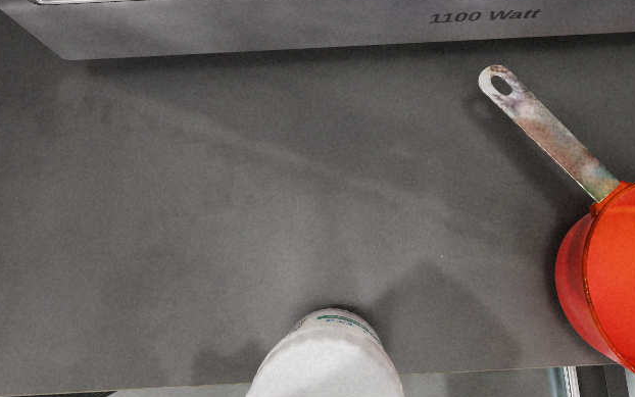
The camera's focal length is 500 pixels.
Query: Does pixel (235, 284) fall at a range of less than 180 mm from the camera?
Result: No
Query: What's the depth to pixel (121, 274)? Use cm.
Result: 27.7 cm
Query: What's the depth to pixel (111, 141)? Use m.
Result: 0.288 m
